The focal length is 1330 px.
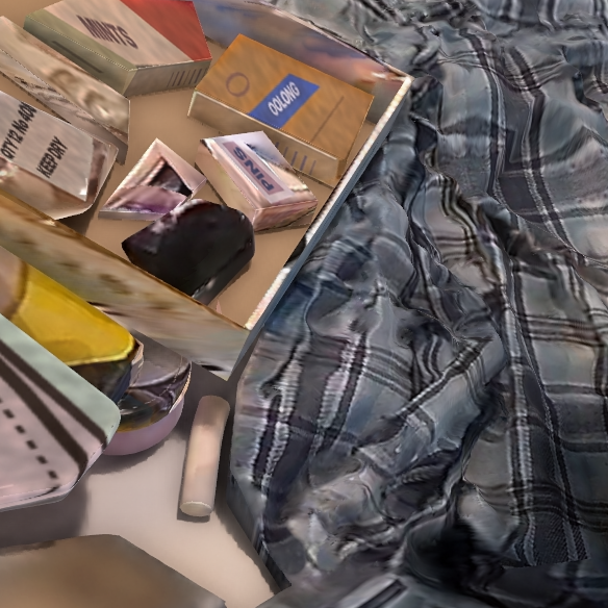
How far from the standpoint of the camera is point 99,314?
575 millimetres

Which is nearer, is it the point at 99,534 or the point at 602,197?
the point at 99,534

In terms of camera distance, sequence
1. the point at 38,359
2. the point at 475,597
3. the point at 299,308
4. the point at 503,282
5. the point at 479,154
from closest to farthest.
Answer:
the point at 38,359 → the point at 475,597 → the point at 299,308 → the point at 503,282 → the point at 479,154

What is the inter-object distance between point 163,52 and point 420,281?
6.72 inches

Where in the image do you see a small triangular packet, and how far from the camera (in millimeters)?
(161, 175), 638 millimeters

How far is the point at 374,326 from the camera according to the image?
0.614m

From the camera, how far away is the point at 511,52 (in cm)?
75.5

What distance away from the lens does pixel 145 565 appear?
0.561 metres

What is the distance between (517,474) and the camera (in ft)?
2.019

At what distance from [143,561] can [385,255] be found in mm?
187

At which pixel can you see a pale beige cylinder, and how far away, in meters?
[208, 411], 0.615 meters

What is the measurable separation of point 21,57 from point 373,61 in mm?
173

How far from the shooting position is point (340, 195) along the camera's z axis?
62.8 centimetres

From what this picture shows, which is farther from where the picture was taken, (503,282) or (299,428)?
(503,282)

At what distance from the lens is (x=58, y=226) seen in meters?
0.568

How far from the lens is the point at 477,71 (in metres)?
0.712

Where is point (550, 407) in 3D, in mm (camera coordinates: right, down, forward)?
(119, 50, 646)

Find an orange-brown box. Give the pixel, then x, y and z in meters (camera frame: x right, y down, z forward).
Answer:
(321, 125), at (0.009, -0.089, 0.662)

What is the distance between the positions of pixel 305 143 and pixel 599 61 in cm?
21.0

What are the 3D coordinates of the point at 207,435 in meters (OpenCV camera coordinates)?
(-0.044, 0.060, 0.608)
